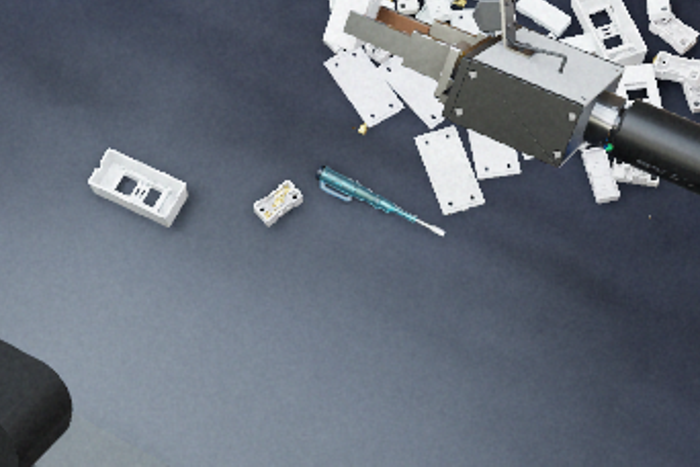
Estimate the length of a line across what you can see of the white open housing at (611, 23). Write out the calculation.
Physical size ≈ 3.7 cm
Edge pixels: (591, 34), (630, 15)
Size in the image = √((630 − 591)² + (34 − 15)²) = 43 px
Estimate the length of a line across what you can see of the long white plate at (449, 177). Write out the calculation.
Physical size ≈ 3.6 cm
Edge pixels: (429, 178), (468, 163)
Size in the image = √((468 − 429)² + (178 − 163)²) = 42 px
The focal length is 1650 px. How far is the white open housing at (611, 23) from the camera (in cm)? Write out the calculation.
Distance = focal length × physical size ÷ size in the image = 1650 × 3.7 ÷ 43 = 142.0 cm
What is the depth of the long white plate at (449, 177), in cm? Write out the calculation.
Distance = focal length × physical size ÷ size in the image = 1650 × 3.6 ÷ 42 = 141.4 cm
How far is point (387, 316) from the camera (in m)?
1.351
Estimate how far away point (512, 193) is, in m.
1.391
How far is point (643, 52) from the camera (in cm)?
141.7
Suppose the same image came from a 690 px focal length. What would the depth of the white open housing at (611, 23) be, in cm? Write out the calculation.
Distance = focal length × physical size ÷ size in the image = 690 × 3.7 ÷ 43 = 59.4 cm
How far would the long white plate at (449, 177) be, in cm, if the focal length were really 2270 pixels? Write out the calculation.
Distance = focal length × physical size ÷ size in the image = 2270 × 3.6 ÷ 42 = 194.6 cm
